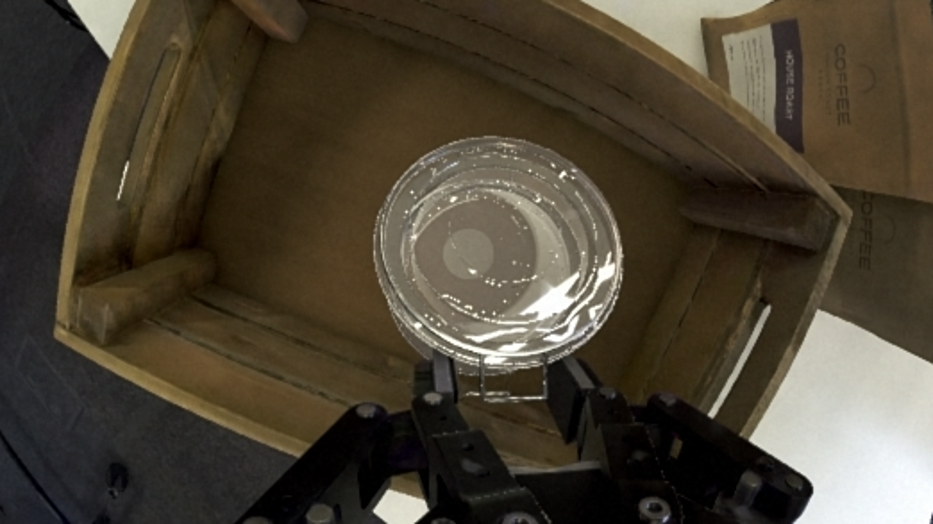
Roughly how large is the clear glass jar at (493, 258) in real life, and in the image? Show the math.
Actual size ≈ 9.0 cm
Endpoints: (406, 171), (580, 346)
Apparent size = √((580 − 406)² + (346 − 171)²) = 247 px
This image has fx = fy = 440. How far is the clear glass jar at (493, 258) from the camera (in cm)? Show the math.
Depth = focal length × actual size / apparent size = 440 × 9.0 / 247 = 16.0 cm
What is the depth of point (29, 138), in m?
0.92
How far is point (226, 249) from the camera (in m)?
0.29
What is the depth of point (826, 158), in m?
0.17
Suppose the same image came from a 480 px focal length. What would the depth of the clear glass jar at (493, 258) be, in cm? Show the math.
Depth = focal length × actual size / apparent size = 480 × 9.0 / 247 = 17.5 cm
